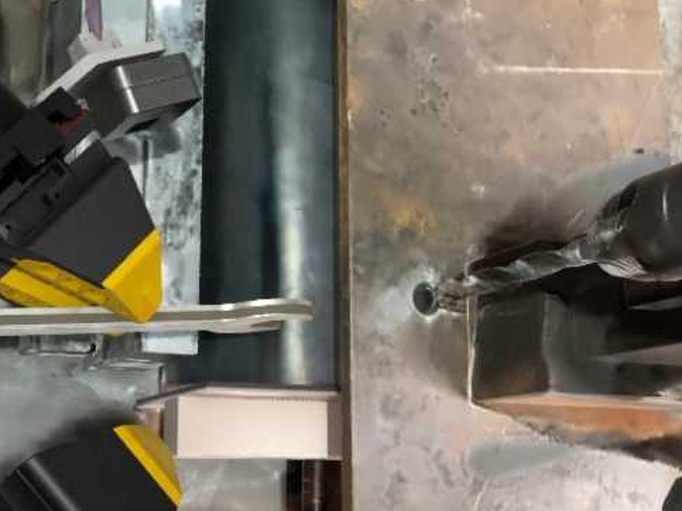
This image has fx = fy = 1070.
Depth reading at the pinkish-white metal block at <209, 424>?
Estimated at 61.1 cm.

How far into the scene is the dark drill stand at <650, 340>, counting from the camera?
Approximately 52.9 cm.

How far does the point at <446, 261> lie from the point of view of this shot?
Somewhere near 63.6 cm.

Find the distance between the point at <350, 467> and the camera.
The point at <350, 467> sits about 58.2 cm away.

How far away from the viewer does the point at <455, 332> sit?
Close to 62.9 cm.

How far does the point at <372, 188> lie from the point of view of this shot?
Estimated at 62.2 cm.

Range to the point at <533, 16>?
Its depth is about 70.5 cm.

